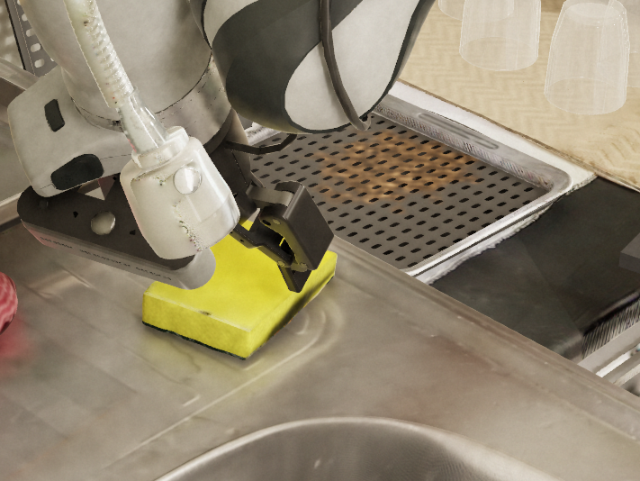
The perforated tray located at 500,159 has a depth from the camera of 1.8 m.
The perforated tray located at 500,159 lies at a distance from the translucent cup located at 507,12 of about 0.2 m.
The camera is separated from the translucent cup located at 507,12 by 2.0 m.
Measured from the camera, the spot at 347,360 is 1.4 m away.
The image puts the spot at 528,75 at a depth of 2.0 m.
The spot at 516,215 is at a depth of 1.7 m.
